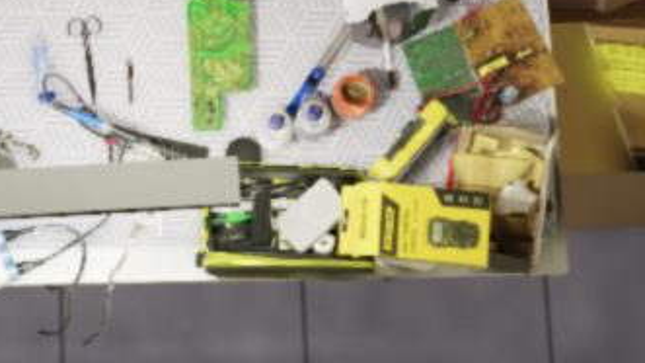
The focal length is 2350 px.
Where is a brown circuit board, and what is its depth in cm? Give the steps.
Position in the image: (509, 26)
Opposite edges: (485, 8), (531, 97)
Size in pixels = √((531 - 485)² + (97 - 8)²) = 100 px
Real size ≈ 16.1 cm
Distance from the camera = focal length × real size / size in pixels = 2350 × 16.1 / 100 = 378.4 cm
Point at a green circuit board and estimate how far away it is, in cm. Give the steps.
Position in the image: (213, 26)
Opposite edges: (189, 63), (251, 60)
Size in pixels = √((251 - 189)² + (63 - 60)²) = 62 px
Real size ≈ 9.9 cm
Distance from the camera = focal length × real size / size in pixels = 2350 × 9.9 / 62 = 375.2 cm
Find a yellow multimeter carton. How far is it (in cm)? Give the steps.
Position in the image: (433, 227)
Opposite edges: (341, 216), (488, 231)
Size in pixels = √((488 - 341)² + (231 - 216)²) = 148 px
Real size ≈ 22.1 cm
Distance from the camera = focal length × real size / size in pixels = 2350 × 22.1 / 148 = 350.9 cm
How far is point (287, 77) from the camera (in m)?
3.779
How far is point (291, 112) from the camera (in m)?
3.761
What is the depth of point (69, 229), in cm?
368.1
